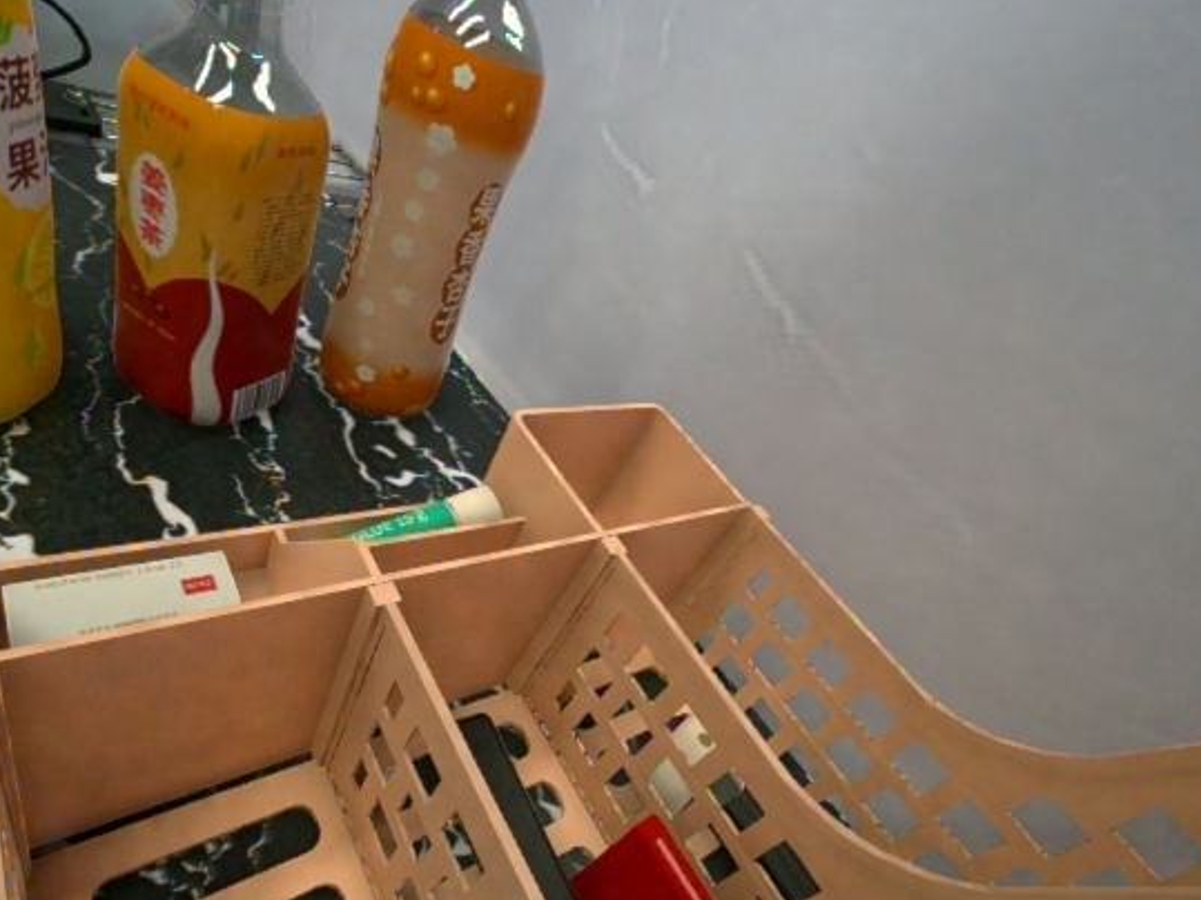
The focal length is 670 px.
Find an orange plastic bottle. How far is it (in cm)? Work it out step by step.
Position in the image: (469, 154)
Endpoints: (367, 170), (500, 201)
Apparent size = sqrt((500 - 367)^2 + (201 - 170)^2) = 137 px
Physical size ≈ 5.9 cm
Distance = focal length * physical size / apparent size = 670 * 5.9 / 137 = 28.9 cm
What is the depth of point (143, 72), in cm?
22.5
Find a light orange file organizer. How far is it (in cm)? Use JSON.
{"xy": [582, 497], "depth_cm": 32.0}
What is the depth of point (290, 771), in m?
0.211
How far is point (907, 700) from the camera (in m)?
0.225
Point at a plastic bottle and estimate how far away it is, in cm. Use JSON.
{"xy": [190, 199], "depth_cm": 23.8}
